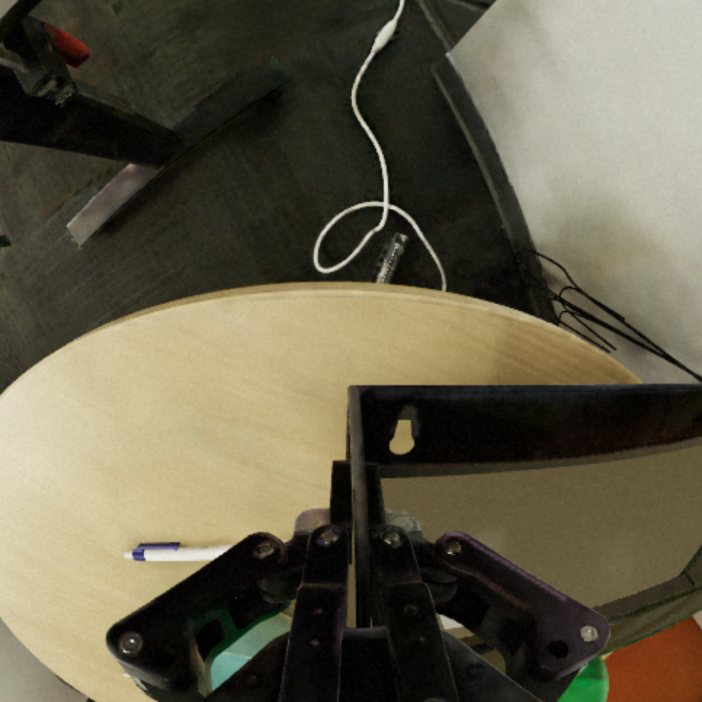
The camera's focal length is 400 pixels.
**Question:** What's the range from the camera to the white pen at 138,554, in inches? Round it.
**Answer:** 10

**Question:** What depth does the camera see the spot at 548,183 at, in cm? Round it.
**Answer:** 64

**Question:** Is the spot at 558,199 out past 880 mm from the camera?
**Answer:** no

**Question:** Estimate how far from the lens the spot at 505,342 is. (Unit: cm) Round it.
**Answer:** 21

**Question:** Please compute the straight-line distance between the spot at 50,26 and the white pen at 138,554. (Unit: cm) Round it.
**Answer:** 44

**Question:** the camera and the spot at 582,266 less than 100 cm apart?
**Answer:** yes

